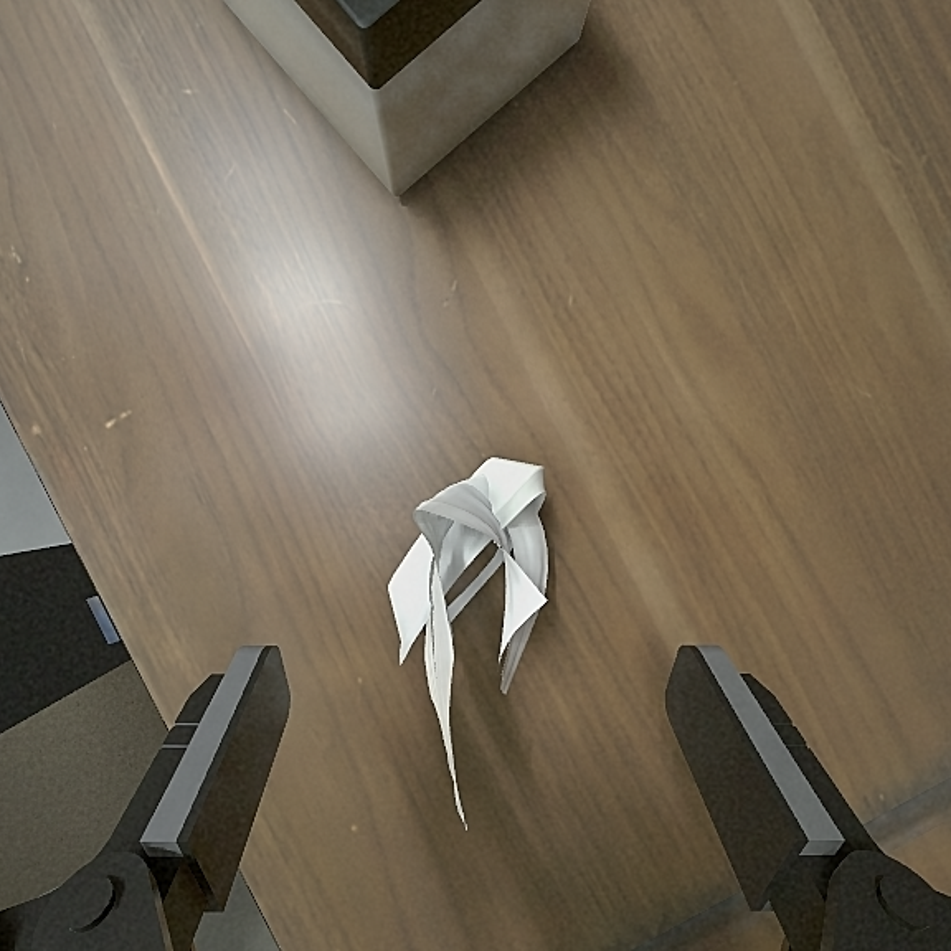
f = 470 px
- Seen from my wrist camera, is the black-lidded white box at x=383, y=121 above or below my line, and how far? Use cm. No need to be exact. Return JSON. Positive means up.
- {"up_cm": 12}
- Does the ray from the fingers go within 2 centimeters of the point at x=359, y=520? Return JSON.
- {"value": false}
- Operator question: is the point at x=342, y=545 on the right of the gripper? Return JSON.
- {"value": false}
